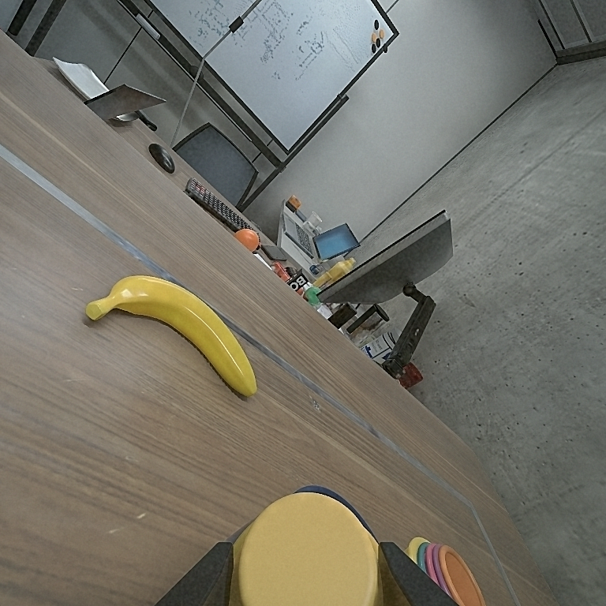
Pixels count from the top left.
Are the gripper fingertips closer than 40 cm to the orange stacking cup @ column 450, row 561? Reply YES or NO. YES.
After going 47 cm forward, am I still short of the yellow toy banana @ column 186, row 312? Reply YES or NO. NO.
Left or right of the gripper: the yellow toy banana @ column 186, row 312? Should be left.
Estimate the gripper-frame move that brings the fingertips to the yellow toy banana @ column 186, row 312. Shift 11.0 cm to the left, 5.4 cm up and 24.0 cm forward.
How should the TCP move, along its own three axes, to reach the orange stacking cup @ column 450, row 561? The TCP reaches the orange stacking cup @ column 450, row 561 after a tool-frame translation of 13.6 cm to the right, 17.7 cm down and 22.3 cm forward.
